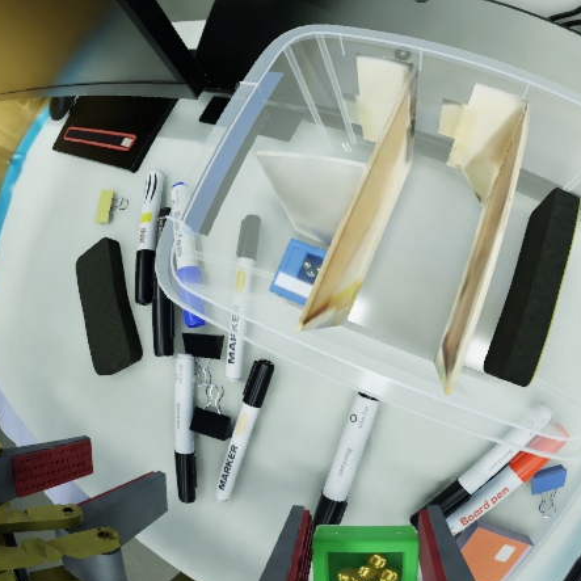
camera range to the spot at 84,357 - 13.5 inches.
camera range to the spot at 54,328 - 14.5 inches.
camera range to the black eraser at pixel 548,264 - 6.4 inches.
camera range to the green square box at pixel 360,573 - 4.2 inches.
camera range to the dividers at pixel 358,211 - 6.6 inches.
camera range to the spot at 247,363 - 10.9 inches.
